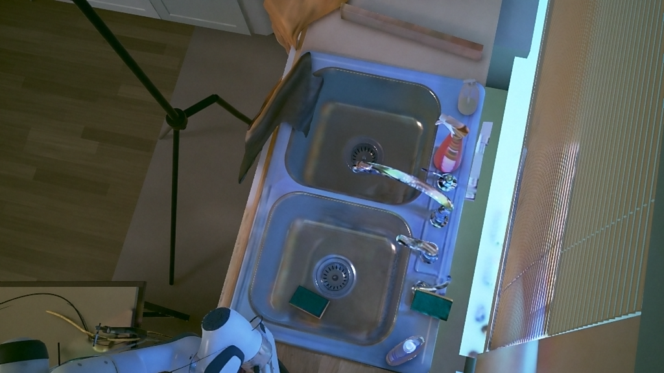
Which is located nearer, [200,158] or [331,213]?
[331,213]

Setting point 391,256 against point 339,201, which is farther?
point 391,256

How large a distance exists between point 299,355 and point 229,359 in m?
0.327

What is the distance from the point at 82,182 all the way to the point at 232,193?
691mm

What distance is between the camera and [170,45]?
3.142 metres

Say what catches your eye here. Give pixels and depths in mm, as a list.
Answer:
- dish cloth [288, 98]: 1898 mm
- faucet spout [411, 180]: 1546 mm
- red spray bottle [450, 162]: 1758 mm
- long rectangular bar [448, 46]: 1910 mm
- sink drain strainer [331, 281]: 2005 mm

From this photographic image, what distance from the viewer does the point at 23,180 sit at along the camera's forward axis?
9.880 ft

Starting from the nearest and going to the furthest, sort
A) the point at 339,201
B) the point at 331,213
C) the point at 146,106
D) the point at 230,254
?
the point at 339,201 < the point at 331,213 < the point at 230,254 < the point at 146,106

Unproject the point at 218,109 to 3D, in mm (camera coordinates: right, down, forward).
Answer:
(-516, -353, 3029)

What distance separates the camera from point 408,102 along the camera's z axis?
6.606 feet

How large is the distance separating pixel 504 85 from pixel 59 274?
6.589 feet

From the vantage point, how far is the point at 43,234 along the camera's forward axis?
2.931 m

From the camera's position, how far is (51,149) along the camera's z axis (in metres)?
3.043

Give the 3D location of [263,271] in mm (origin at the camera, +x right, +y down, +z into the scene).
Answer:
(-192, 239, 1863)

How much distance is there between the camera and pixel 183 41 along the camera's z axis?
10.310ft

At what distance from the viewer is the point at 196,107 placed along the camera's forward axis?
6.556 feet

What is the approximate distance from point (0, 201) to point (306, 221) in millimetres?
1724

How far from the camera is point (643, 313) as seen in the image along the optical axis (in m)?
0.606
